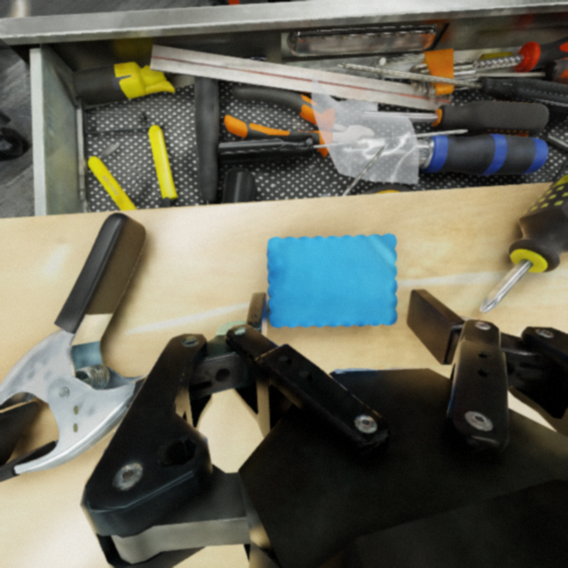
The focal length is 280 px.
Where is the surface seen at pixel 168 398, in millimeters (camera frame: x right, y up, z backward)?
(-31, -31, -76)

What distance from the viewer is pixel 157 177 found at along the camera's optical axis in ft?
0.96

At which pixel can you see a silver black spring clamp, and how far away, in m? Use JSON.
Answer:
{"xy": [90, 393], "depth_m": 0.136}

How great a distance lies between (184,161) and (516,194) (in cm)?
28.4

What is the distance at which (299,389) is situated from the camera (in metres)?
0.07

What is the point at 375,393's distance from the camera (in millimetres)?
80

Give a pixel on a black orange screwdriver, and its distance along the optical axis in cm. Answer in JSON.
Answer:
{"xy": [492, 114], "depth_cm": 26.8}

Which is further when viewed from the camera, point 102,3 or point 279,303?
point 102,3

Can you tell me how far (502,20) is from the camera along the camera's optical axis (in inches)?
10.75

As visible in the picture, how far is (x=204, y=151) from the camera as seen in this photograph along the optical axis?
10.77 inches

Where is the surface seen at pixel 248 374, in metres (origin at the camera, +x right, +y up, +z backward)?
(-0.013, -0.035, -0.108)

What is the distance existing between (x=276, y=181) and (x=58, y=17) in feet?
0.74

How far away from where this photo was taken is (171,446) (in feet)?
0.20

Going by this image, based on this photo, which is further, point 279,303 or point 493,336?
point 279,303

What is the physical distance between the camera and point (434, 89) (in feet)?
0.95

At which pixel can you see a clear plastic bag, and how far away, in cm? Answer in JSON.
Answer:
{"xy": [349, 125], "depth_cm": 27.4}

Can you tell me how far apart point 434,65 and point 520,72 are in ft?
0.31

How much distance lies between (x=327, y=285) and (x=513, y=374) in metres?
0.08

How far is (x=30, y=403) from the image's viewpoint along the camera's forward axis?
15.7 centimetres

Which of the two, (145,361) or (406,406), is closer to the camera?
(406,406)

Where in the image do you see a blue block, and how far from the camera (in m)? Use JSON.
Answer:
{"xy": [364, 279], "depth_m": 0.138}
